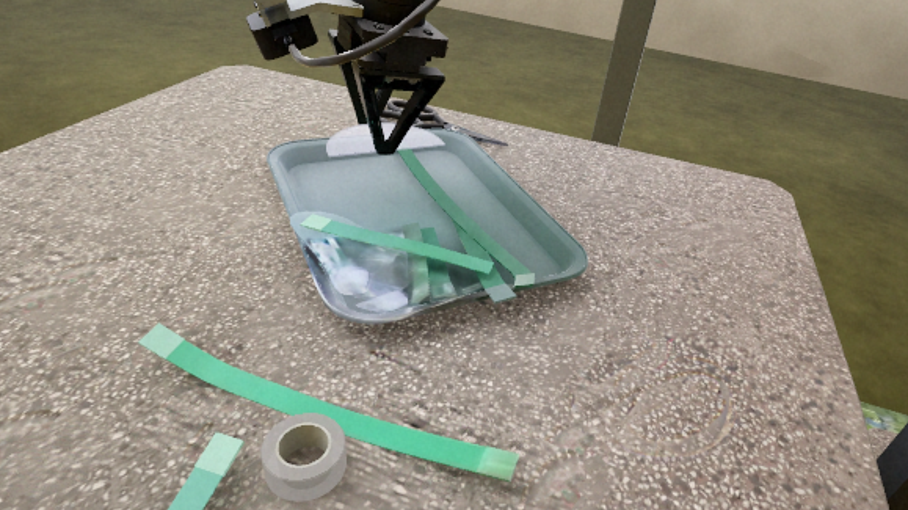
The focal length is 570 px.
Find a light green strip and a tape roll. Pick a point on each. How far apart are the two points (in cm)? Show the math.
Light green strip: pixel (494, 468), depth ≈ 29.5 cm
Tape roll: pixel (328, 433), depth ≈ 29.6 cm
Offset in the image plane ≈ 8.8 cm
Depth offset = 29.6 - 29.5 = 0.1 cm
Total distance = √(offset in the image plane² + depth offset²) = √(8.8² + 0.1²) = 8.8 cm
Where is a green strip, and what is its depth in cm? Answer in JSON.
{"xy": [483, 237], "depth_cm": 47.5}
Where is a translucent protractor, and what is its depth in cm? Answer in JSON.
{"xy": [355, 142], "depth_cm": 48.2}
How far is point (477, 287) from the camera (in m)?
0.43
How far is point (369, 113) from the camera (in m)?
0.44
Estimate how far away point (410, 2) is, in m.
0.41
